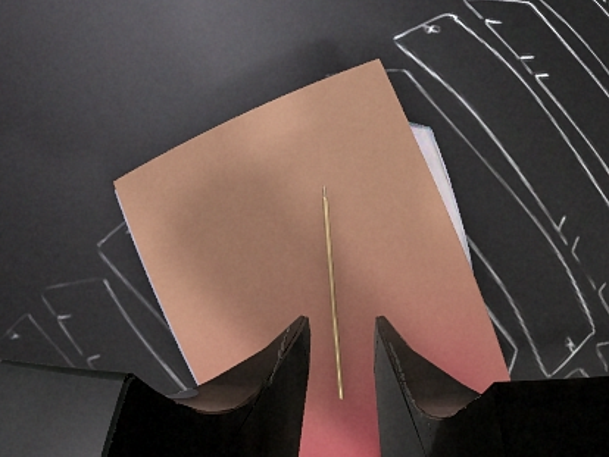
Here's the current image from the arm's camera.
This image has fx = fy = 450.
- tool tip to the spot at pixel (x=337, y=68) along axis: 18.3 cm
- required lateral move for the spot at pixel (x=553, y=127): right
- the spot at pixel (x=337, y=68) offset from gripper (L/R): left: 0.8 cm
